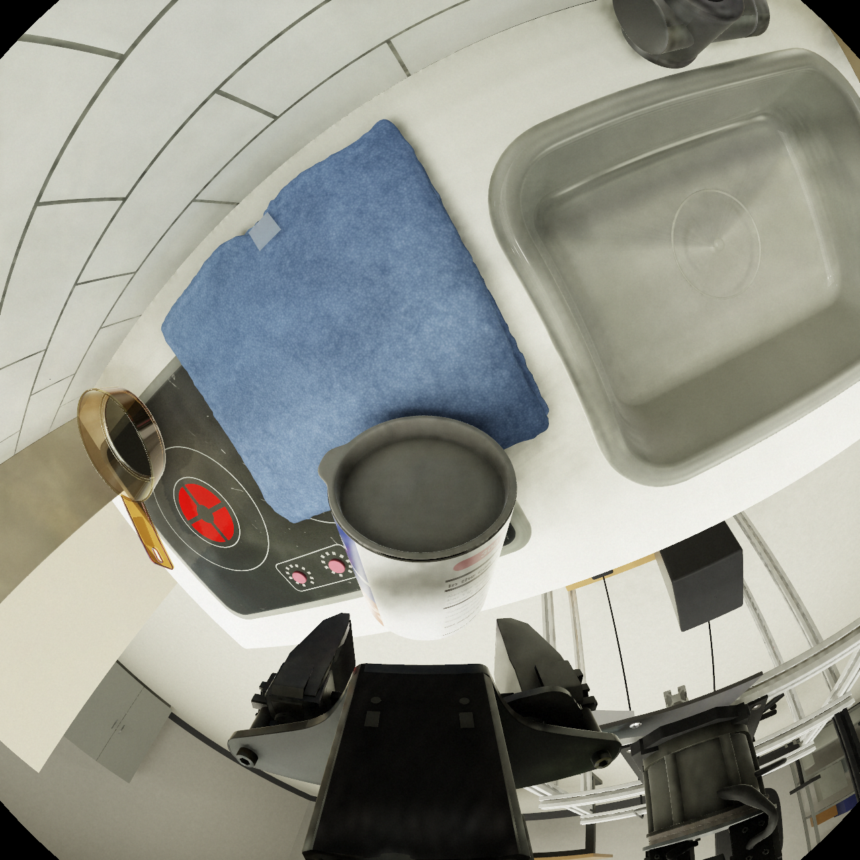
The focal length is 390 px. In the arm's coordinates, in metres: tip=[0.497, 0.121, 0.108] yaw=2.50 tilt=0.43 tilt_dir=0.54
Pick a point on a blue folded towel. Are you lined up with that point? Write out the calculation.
Blue folded towel: pixel (367, 311)
Where the gripper would land: (429, 620)
Gap right in the image ≈ -0.035 m
Gap up in the image ≈ 0.107 m
Image right, in the arm's axes = (cos(yaw), sin(yaw)) = (cos(2.50), sin(2.50)) = (-0.801, 0.598)
Image up, in the arm's axes = (-sin(yaw), cos(yaw)) = (-0.598, -0.801)
Move = gap right × image right + gap up × image up = -0.035 × (-0.801, 0.598) + 0.107 × (-0.598, -0.801) = (-0.036, -0.107) m
New position = tip + move = (0.497, 0.121) + (-0.036, -0.107) = (0.461, 0.014) m
Distance to move = √((-0.036)² + (-0.107)²) = 0.113 m
Lined up (within 0.02 m)? 0.113 ≥ 0.02, so no
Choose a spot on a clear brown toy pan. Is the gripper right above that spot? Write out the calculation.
Clear brown toy pan: pixel (140, 445)
Where the gripper would land: (429, 620)
Gap right in the image ≈ -0.220 m
Gap up in the image ≈ 0.023 m
Image right, in the arm's axes = (cos(yaw), sin(yaw)) = (cos(2.50), sin(2.50)) = (-0.801, 0.598)
Image up, in the arm's axes = (-sin(yaw), cos(yaw)) = (-0.598, -0.801)
Move = gap right × image right + gap up × image up = -0.220 × (-0.801, 0.598) + 0.023 × (-0.598, -0.801) = (0.162, -0.150) m
New position = tip + move = (0.497, 0.121) + (0.162, -0.150) = (0.659, -0.029) m
Distance to move = √(0.162² + (-0.150)²) = 0.221 m
Lined up (within 0.02 m)? 0.221 ≥ 0.02, so no
